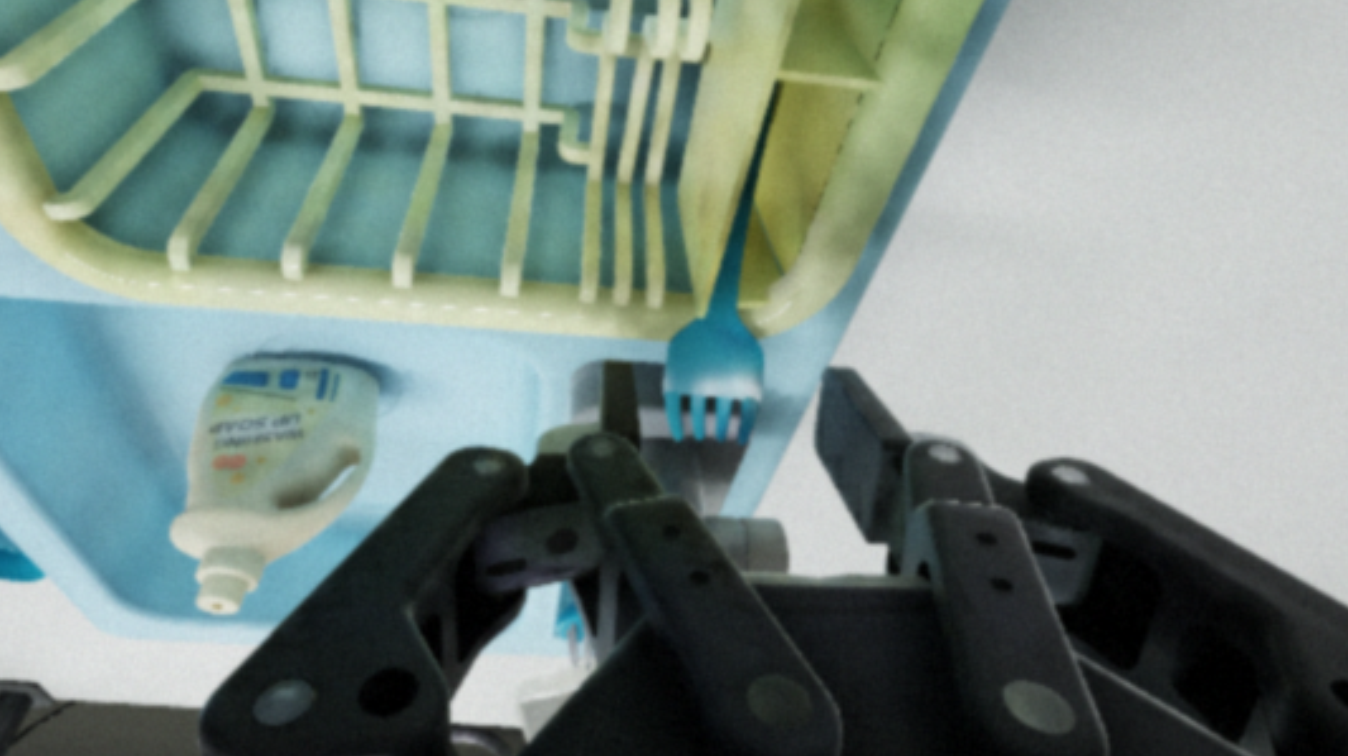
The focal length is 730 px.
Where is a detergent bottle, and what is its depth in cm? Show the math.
Pixel: (256, 410)
Opposite edges: (248, 591), (304, 359)
Size in the image = √((304 - 248)² + (591 - 359)²) = 239 px
Actual size ≈ 8.4 cm
Distance = focal length × actual size / size in the image = 730 × 8.4 / 239 = 25.7 cm
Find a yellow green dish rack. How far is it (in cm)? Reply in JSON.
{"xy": [823, 41], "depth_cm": 14.3}
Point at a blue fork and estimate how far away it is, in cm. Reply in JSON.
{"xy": [696, 362], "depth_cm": 17.5}
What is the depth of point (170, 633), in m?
0.323
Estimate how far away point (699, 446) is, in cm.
19.6
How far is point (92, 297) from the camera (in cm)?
17.8
